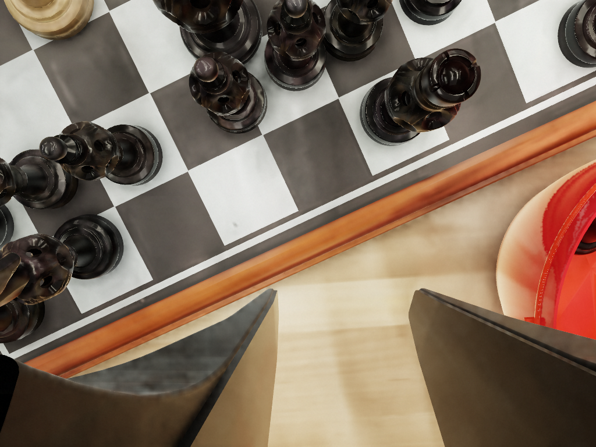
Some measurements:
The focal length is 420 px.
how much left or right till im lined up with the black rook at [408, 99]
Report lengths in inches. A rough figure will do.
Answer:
1 inch to the right
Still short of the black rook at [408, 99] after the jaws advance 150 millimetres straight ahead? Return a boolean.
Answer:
false
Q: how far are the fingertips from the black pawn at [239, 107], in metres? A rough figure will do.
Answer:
0.08 metres
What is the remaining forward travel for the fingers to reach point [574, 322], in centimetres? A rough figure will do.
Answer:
6 centimetres
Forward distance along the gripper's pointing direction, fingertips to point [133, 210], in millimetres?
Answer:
83 millimetres
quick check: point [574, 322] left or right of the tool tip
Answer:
right
